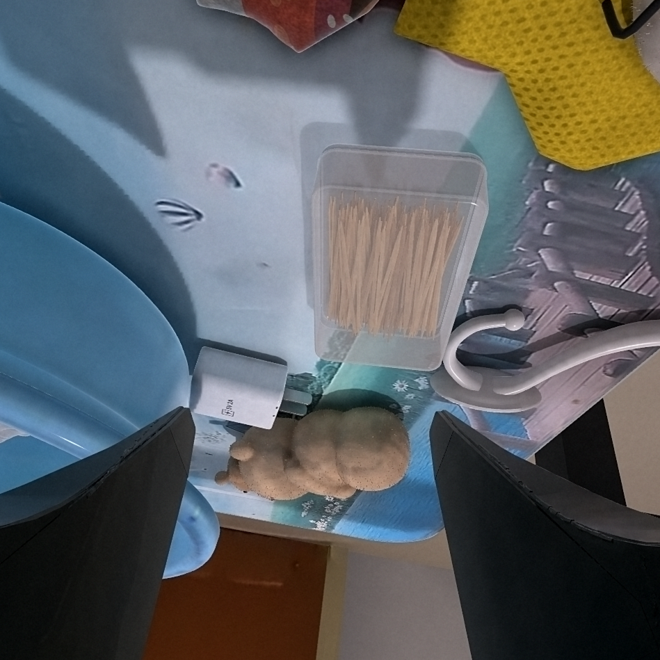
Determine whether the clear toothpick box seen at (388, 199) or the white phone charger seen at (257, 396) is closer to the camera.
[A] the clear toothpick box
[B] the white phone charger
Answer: A
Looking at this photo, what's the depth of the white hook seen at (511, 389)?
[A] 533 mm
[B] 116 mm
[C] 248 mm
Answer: C
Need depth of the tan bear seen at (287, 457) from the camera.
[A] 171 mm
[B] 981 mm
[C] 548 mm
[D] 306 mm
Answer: D
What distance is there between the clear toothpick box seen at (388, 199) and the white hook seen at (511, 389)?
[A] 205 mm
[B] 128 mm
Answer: B
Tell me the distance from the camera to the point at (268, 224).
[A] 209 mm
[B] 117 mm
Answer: A
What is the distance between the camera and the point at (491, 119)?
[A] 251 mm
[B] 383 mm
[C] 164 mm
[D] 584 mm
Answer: C
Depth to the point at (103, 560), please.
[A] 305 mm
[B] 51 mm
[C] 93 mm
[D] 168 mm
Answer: C
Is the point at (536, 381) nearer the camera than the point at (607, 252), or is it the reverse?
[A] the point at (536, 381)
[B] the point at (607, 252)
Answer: B
